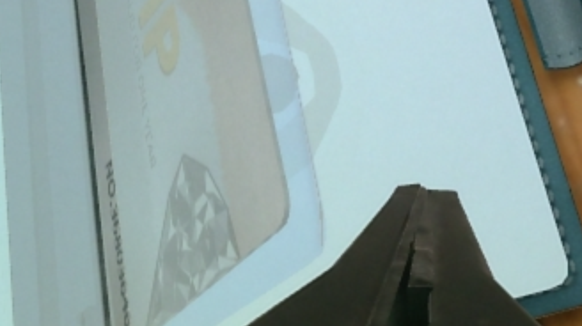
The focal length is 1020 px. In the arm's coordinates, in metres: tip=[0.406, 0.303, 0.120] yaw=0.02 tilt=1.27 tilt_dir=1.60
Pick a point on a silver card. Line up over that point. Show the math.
Silver card: pixel (94, 98)
Where the gripper would land: (436, 242)
Gap right in the picture ≈ -0.061 m
Gap up in the picture ≈ 0.022 m
Picture right, in the arm's axes = (cos(yaw), sin(yaw)) = (cos(0.02), sin(0.02)) = (1.000, 0.020)
Picture up, in the arm's axes = (-sin(yaw), cos(yaw)) = (-0.020, 1.000)
Move = gap right × picture right + gap up × picture up = -0.061 × (1.000, 0.020) + 0.022 × (-0.020, 1.000) = (-0.061, 0.021) m
Goal = tip + move = (0.406, 0.303) + (-0.061, 0.021) = (0.345, 0.324) m
Length of the move = √((-0.061)² + 0.021²) = 0.065 m
Already lined up (within 0.02 m)? 0.065 ≥ 0.02, so no
